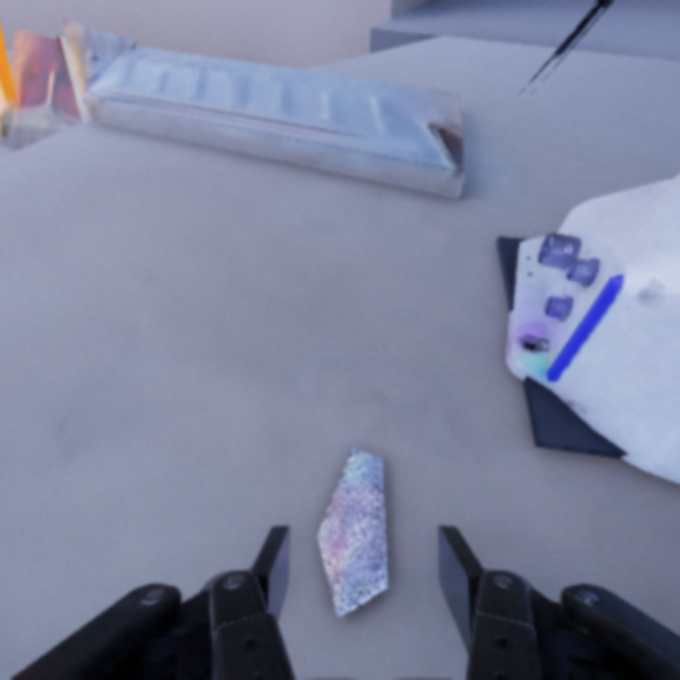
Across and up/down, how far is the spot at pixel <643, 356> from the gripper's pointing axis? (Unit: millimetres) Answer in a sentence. The alignment correction needed for the spot at pixel <643, 356> in the gripper's own frame is 139 mm to the right and 77 mm up.
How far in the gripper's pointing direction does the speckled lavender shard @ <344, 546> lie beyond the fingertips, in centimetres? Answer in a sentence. Moving straight along its axis, the tool tip reaches the level of the speckled lavender shard @ <344, 546> after 3.1 cm.
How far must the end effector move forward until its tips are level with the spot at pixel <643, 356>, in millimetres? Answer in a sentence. The forward distance from the fingertips along the tool axis to the spot at pixel <643, 356> is 26 mm.
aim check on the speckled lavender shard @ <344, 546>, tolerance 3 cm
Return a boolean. True
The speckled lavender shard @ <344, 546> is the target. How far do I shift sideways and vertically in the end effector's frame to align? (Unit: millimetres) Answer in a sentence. To center the speckled lavender shard @ <344, 546> on the tool axis, the gripper moves 8 mm to the left and 14 mm down.
